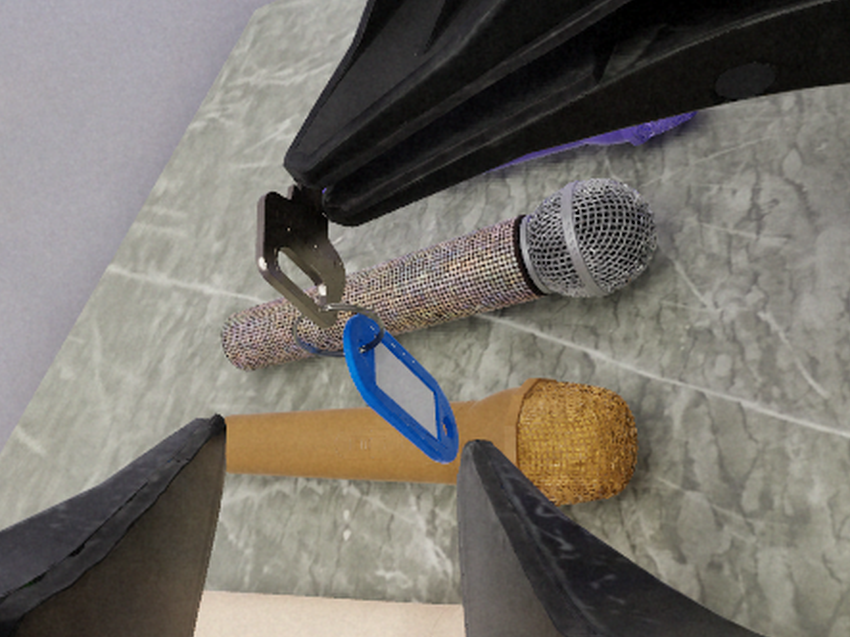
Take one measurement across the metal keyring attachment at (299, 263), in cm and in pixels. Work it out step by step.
True span ≈ 2.7 cm
Endpoints: (279, 194), (319, 327)
Apparent span = √((319 − 279)² + (327 − 194)²) = 139 px
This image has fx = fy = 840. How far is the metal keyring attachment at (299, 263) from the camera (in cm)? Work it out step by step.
Depth = focal length × true span ÷ apparent span = 840 × 2.7 ÷ 139 = 16.3 cm
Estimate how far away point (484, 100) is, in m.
0.157
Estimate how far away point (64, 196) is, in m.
0.666
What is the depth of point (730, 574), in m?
0.281
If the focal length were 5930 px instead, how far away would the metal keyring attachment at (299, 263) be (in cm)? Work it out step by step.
Depth = focal length × true span ÷ apparent span = 5930 × 2.7 ÷ 139 = 115.2 cm
